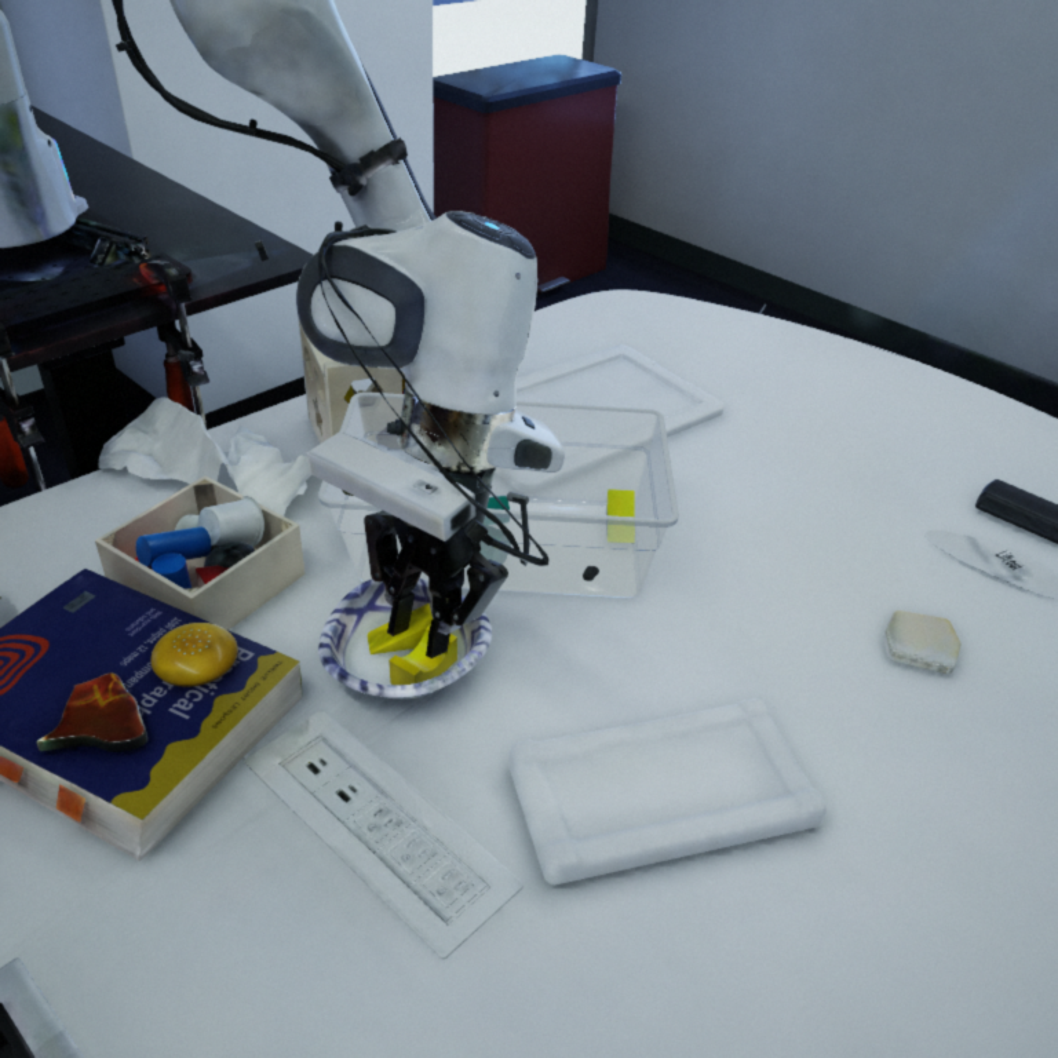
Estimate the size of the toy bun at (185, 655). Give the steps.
Physical span ≈ 6.7 cm
Edge pixels: (151, 655), (236, 655)
Span in the image = 236 − 151 = 85 px
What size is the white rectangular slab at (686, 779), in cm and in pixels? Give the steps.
Physical span ≈ 22.6 cm
Edge pixels: (524, 816), (793, 756)
Span in the image = √((793 − 524)² + (816 − 756)²) = 276 px
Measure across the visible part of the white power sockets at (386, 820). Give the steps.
Physical span ≈ 8.1 cm
Edge pixels: (344, 863), (417, 789)
Span in the image = √((417 − 344)² + (863 − 789)²) = 104 px
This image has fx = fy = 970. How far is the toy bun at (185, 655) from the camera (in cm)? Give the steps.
Distance = focal length × physical span / span in the image = 970 × 6.7 / 85 = 76.5 cm
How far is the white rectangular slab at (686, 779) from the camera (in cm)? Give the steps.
Distance = focal length × physical span / span in the image = 970 × 22.6 / 276 = 79.4 cm
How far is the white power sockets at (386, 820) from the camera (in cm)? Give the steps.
Distance = focal length × physical span / span in the image = 970 × 8.1 / 104 = 75.5 cm
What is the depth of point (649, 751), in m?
0.785
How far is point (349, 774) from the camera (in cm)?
77.3
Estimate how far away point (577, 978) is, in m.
0.654
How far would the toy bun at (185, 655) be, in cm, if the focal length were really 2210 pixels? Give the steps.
Distance = focal length × physical span / span in the image = 2210 × 6.7 / 85 = 174.2 cm
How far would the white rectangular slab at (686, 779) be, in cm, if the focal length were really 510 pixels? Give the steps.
Distance = focal length × physical span / span in the image = 510 × 22.6 / 276 = 41.8 cm
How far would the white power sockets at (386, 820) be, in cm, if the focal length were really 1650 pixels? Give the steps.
Distance = focal length × physical span / span in the image = 1650 × 8.1 / 104 = 128.5 cm
